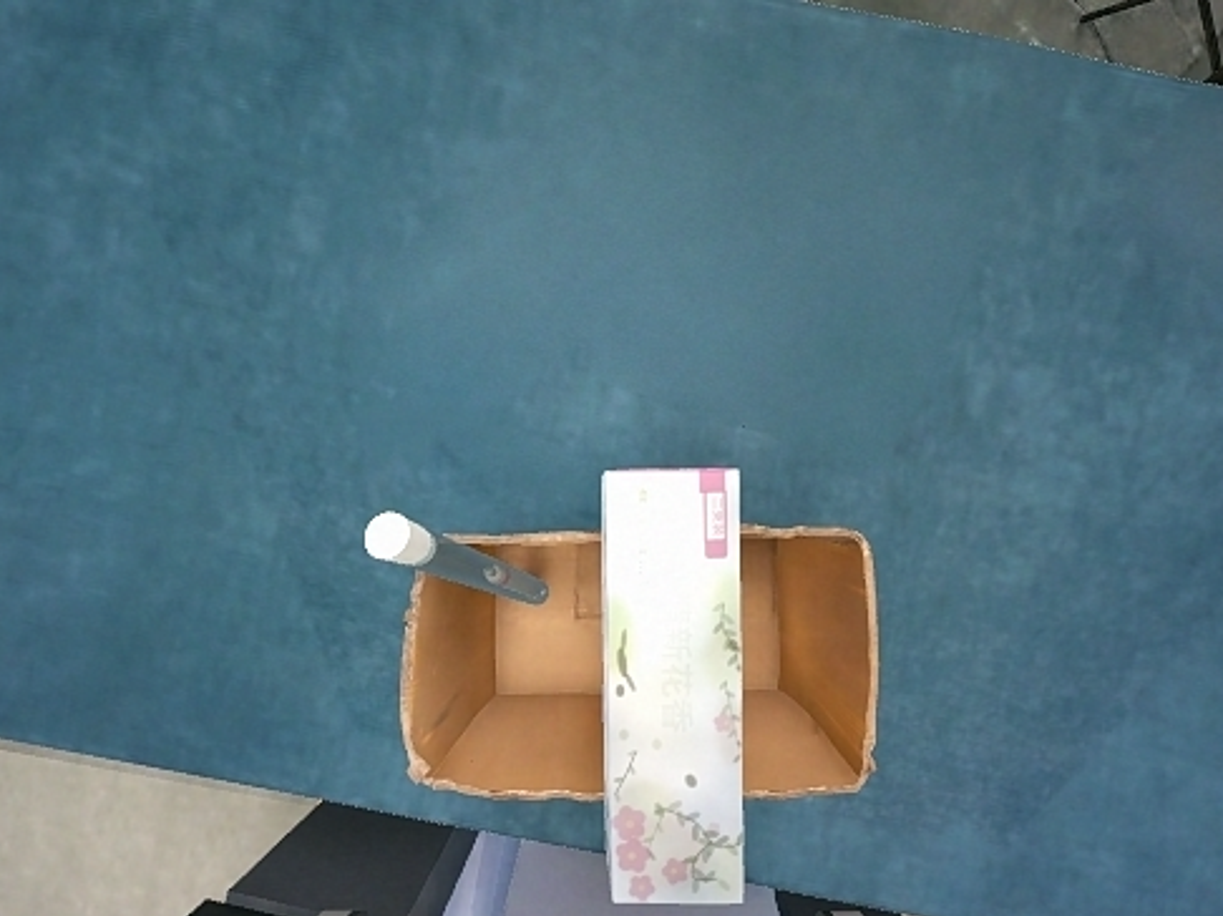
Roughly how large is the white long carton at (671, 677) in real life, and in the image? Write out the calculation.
True size ≈ 18.9 cm
Edge pixels: (669, 470), (675, 903)
Size in the image = √((675 − 669)² + (903 − 470)²) = 433 px
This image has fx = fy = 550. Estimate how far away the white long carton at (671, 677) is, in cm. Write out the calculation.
Depth = focal length × true size ÷ size in the image = 550 × 18.9 ÷ 433 = 24.0 cm
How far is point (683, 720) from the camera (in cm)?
24.1
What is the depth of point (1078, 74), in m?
0.453
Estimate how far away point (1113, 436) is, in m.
0.447
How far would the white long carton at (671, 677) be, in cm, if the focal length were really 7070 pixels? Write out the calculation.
Depth = focal length × true size ÷ size in the image = 7070 × 18.9 ÷ 433 = 308.6 cm
